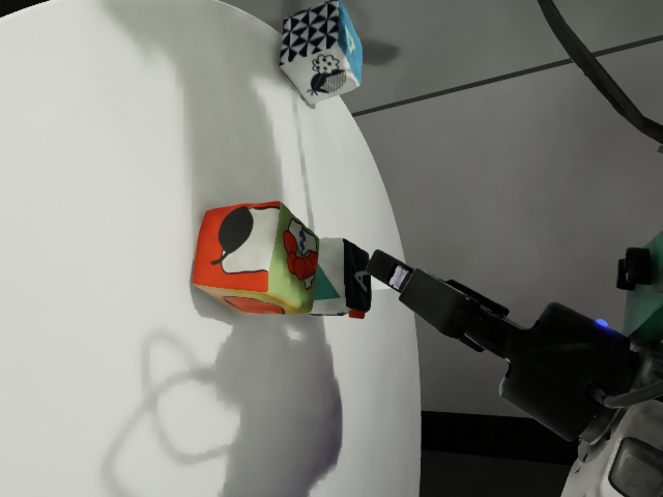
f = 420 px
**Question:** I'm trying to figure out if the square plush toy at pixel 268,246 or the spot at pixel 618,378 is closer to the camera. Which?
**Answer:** the spot at pixel 618,378

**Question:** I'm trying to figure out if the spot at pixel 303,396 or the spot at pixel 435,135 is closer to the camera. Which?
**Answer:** the spot at pixel 303,396

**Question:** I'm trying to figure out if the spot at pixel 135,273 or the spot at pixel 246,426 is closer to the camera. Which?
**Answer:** the spot at pixel 135,273

